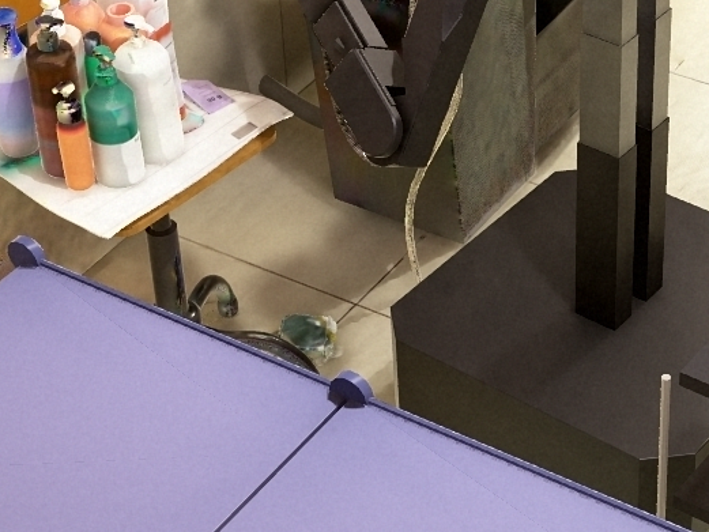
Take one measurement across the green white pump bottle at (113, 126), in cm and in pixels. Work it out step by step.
Physical size ≈ 17.0 cm
Opposite edges: (107, 85), (122, 187)
Size in pixels = √((122 - 107)² + (187 - 85)²) = 103 px
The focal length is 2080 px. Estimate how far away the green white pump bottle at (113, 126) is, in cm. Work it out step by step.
Distance from the camera = focal length · physical size / size in pixels = 2080 · 17.0 / 103 = 343.3 cm
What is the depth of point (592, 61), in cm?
319.1
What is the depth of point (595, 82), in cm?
320.8
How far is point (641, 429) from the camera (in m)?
3.26
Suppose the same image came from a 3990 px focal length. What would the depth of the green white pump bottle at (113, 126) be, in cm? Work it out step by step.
Distance from the camera = focal length · physical size / size in pixels = 3990 · 17.0 / 103 = 658.5 cm
